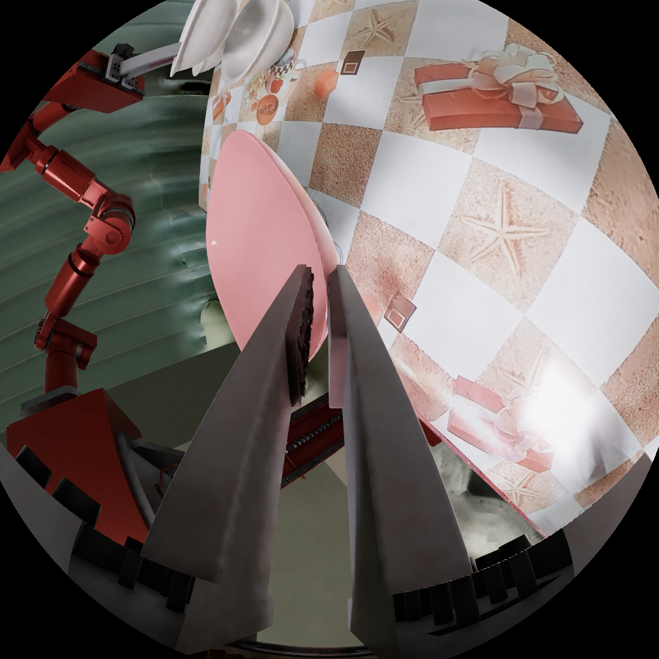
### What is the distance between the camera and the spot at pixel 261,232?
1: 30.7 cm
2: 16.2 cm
2

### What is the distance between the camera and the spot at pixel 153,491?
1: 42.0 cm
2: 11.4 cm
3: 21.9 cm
3

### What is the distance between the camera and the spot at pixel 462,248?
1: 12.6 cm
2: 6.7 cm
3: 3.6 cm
1

